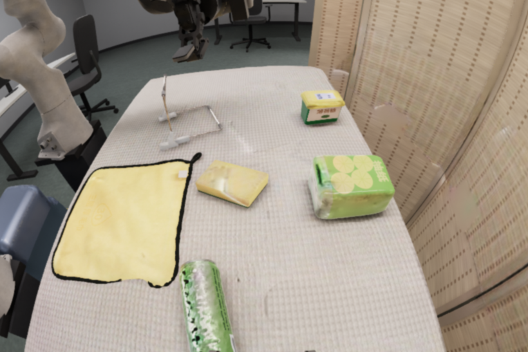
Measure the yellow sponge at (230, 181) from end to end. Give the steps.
Actual span ≈ 11.4 cm
Edge pixels: (203, 172), (261, 192)
Span in the image = √((261 − 203)² + (192 − 172)²) = 61 px
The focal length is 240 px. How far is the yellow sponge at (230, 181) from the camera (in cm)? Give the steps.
Depth = focal length × actual span ÷ span in the image = 240 × 11.4 ÷ 61 = 44.9 cm
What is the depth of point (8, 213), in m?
0.38
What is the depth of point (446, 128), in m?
0.62
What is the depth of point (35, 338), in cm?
24.2
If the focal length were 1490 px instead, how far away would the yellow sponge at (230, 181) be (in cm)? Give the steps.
Depth = focal length × actual span ÷ span in the image = 1490 × 11.4 ÷ 61 = 278.5 cm
